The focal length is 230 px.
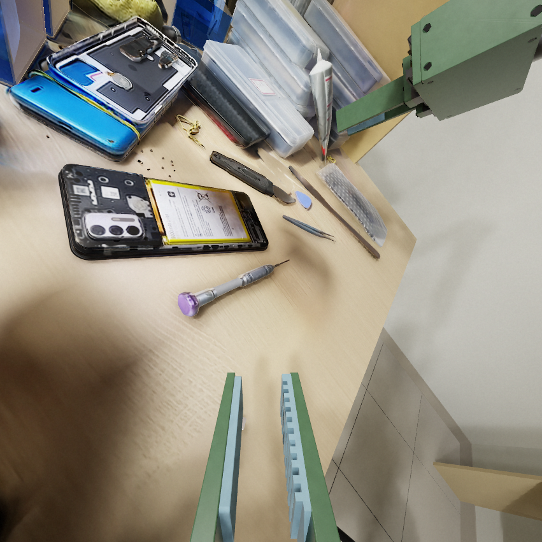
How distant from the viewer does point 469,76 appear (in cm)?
20.8

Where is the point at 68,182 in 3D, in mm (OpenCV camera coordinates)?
(-136, -59, 150)

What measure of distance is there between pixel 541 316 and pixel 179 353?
175.0 cm

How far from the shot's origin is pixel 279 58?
1.289 feet

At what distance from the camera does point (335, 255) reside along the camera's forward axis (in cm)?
33.1

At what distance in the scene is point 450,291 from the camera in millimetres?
1374

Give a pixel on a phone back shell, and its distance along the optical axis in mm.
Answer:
(139, 80), 234 mm

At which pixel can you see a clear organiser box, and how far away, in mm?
[292, 132], 348 mm

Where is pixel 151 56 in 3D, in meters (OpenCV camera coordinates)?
(-0.136, -0.240, 0.261)

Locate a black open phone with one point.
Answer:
(201, 212)

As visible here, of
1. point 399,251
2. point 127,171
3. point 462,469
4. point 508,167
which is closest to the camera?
point 127,171

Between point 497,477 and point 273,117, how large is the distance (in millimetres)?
1967

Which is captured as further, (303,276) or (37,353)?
(303,276)

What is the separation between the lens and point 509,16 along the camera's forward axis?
166 millimetres

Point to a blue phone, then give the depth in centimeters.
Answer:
[106,129], 18.8 centimeters

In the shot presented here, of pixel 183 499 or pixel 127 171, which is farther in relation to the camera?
pixel 127 171

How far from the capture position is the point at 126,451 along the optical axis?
0.113 metres

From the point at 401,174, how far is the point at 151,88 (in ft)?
4.471

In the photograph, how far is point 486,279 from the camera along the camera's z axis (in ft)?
4.142

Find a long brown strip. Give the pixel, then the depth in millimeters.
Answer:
(323,202), 385 millimeters

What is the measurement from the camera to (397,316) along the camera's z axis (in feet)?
5.258

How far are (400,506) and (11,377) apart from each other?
171.1cm
